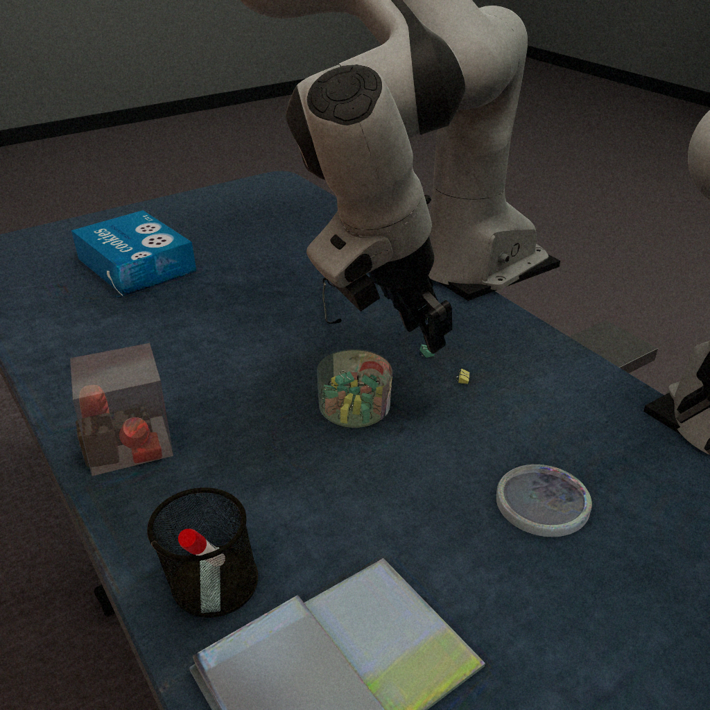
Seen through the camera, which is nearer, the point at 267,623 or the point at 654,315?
the point at 267,623

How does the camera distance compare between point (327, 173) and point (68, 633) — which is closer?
point (327, 173)

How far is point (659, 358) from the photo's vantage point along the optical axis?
2.394 m

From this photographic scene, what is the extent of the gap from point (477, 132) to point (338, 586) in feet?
2.262

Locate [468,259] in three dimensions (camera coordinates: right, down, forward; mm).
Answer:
(176, -148, 1188)

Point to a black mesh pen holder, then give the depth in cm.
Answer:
(233, 591), 72.4 cm

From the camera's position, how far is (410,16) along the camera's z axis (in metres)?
0.782

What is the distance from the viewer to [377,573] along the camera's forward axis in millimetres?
739

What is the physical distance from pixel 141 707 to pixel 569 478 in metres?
1.006

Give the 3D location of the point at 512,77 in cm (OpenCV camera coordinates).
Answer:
(22.1, -38.9, 107.1)

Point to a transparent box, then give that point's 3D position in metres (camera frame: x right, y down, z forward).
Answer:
(126,408), at (-0.247, 0.057, 0.826)

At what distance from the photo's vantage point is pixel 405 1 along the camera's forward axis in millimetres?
1020

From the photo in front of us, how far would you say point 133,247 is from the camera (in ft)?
3.987

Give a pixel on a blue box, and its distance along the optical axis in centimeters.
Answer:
[157, 247], 121.4 centimeters

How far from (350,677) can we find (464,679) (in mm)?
98

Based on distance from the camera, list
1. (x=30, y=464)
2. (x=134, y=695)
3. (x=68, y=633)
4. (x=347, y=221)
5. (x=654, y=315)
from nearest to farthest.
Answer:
1. (x=347, y=221)
2. (x=134, y=695)
3. (x=68, y=633)
4. (x=30, y=464)
5. (x=654, y=315)

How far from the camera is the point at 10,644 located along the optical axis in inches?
60.36

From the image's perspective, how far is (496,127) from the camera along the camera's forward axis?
43.85 inches

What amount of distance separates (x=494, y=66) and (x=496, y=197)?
0.742ft

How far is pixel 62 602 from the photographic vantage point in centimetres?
161.8
